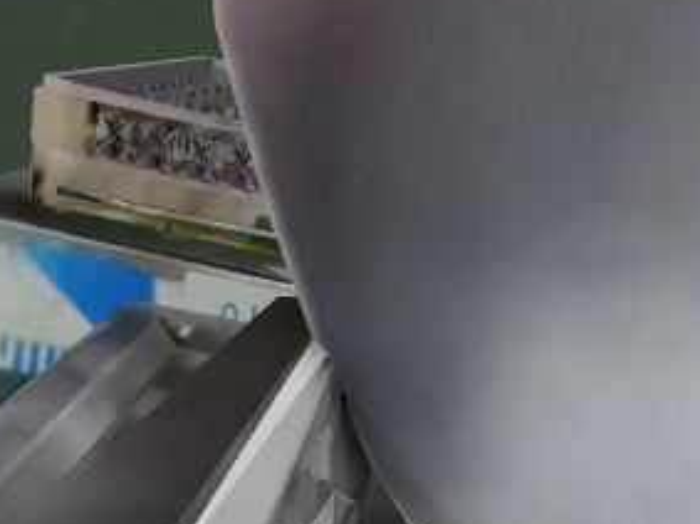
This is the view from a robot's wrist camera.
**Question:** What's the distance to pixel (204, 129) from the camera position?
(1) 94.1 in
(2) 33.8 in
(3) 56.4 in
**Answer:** 2

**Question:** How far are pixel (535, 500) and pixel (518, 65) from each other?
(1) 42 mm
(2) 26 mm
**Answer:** 2

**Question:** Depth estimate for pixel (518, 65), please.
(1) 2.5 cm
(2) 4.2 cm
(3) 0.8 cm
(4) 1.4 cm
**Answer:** 2

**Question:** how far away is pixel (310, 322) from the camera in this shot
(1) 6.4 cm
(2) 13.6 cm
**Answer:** 1

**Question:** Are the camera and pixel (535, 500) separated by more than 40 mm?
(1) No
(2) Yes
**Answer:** 2

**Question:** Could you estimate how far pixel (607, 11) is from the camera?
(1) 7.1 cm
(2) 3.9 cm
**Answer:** 2

